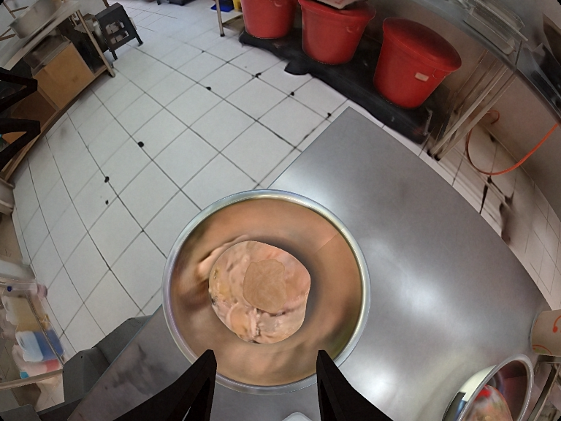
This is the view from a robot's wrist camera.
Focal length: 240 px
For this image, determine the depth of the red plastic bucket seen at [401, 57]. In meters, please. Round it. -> 0.96
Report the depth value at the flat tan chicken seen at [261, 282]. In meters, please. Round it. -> 0.21
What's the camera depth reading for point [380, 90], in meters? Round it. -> 1.29
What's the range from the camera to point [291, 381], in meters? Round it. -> 0.16
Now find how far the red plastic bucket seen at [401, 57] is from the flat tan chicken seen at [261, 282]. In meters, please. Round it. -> 1.32
